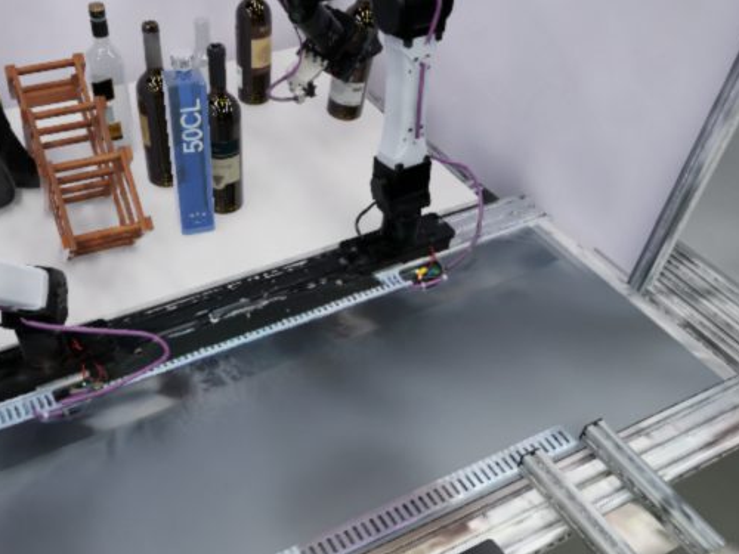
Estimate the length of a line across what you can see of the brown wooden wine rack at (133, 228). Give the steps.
Physical size: about 32.5 cm
Opposite edges: (52, 62), (108, 249)
Apparent size = sqrt((108 - 52)^2 + (249 - 62)^2) = 195 px
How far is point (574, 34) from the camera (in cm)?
118.3
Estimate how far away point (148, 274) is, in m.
1.236
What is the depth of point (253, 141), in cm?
151.1
